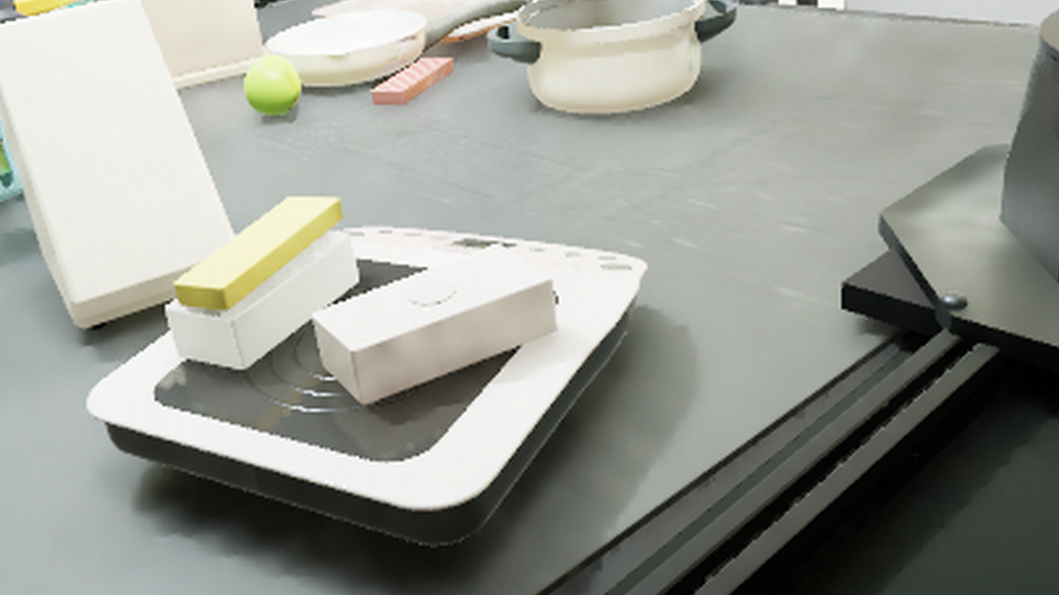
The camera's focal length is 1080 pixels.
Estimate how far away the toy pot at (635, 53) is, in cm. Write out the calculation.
Real size: about 12.7 cm
Opposite edges: (490, 47), (699, 47)
Apparent size = 699 - 490 = 209 px
Depth = focal length * real size / apparent size = 1080 * 12.7 / 209 = 65.6 cm
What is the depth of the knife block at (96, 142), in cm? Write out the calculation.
Real size: about 13.9 cm
Opposite edges: (45, 13), (161, 303)
Apparent size = sqrt((161 - 45)^2 + (303 - 13)^2) = 312 px
Depth = focal length * real size / apparent size = 1080 * 13.9 / 312 = 48.1 cm
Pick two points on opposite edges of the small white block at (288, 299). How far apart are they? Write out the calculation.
Real size: about 7.4 cm
Opposite edges: (176, 349), (356, 269)
Apparent size = sqrt((356 - 176)^2 + (349 - 269)^2) = 197 px
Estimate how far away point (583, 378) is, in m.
0.357
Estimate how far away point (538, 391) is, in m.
0.333
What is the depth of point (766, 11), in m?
0.812
